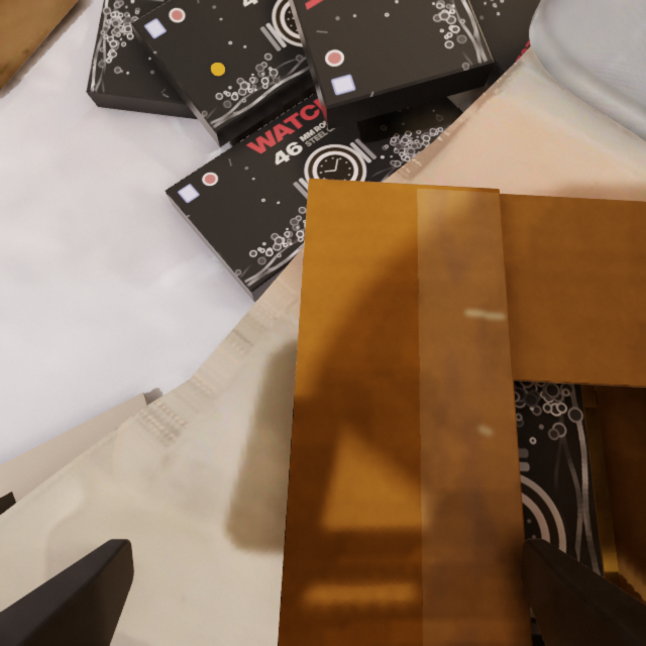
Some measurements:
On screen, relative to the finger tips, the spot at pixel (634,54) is higher.
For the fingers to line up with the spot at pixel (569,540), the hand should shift 0.08 m right.
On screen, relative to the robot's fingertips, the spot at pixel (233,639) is lower.
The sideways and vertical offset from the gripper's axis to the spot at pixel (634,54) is 0.13 m right and 0.14 m up.
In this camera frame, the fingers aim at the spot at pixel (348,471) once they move up.
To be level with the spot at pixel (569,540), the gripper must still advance 0.03 m.
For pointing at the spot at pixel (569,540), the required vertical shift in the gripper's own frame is down.
